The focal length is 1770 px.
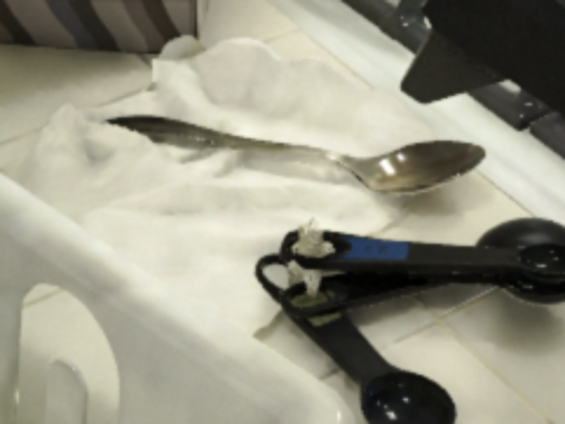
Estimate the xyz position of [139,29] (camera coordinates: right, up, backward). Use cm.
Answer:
(-7.3, 9.4, -91.3)

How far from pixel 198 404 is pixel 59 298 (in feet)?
0.64

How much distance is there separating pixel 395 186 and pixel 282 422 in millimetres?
276

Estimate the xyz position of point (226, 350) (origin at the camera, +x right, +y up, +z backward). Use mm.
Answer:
(-18, -46, -587)

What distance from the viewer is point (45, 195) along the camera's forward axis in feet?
2.69

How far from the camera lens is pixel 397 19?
3.118ft

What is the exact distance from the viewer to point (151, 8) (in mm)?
905

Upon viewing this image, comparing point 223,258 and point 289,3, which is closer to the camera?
point 223,258

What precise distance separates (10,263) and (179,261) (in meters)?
0.15

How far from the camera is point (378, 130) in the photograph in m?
0.86

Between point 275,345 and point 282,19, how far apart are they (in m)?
0.25

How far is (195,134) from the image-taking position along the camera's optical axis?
850mm

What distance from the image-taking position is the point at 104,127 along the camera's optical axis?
2.792 ft

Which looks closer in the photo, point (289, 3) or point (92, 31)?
point (92, 31)

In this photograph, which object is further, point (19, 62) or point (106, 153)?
point (19, 62)

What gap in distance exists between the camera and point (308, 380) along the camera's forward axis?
57.6cm

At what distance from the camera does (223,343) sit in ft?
1.93
